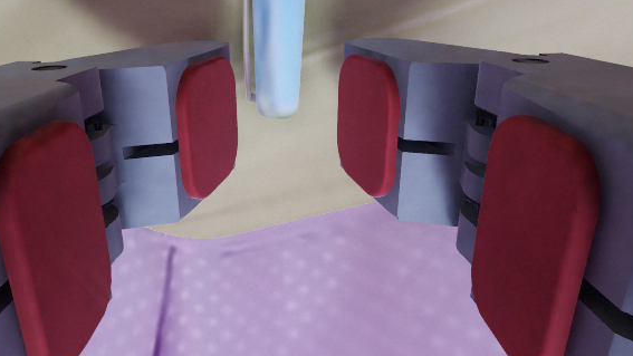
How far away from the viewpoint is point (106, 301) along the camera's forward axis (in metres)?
0.07

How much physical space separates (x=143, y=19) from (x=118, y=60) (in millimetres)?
57

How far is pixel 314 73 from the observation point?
171 millimetres

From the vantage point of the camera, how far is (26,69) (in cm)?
8.1

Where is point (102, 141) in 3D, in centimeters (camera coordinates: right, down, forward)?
(-3.9, -0.7, 8.7)

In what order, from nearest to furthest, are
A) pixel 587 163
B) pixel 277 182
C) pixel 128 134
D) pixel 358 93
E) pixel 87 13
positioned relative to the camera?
pixel 587 163 → pixel 128 134 → pixel 358 93 → pixel 87 13 → pixel 277 182

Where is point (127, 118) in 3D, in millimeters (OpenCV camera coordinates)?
(-38, -12, 95)

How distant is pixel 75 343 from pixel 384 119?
71 mm

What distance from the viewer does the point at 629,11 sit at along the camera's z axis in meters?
0.16

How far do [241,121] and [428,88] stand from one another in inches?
4.12

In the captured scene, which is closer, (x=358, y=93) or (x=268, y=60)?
(x=358, y=93)

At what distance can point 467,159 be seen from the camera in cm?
9.9

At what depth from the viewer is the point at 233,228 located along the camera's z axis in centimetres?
25.8

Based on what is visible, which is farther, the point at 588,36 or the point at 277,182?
the point at 277,182

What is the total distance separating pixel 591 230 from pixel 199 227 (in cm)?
22.2

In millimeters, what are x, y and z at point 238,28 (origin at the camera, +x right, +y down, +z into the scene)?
(-25, -47, 155)

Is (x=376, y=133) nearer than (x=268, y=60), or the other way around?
(x=376, y=133)

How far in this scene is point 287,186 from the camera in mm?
228

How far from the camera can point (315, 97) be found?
181 millimetres

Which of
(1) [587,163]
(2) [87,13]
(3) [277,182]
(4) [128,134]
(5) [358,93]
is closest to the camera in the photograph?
(1) [587,163]

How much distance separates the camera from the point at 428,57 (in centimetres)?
10.3

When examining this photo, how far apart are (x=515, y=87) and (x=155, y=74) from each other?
0.06 meters

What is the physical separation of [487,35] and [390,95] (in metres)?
0.08
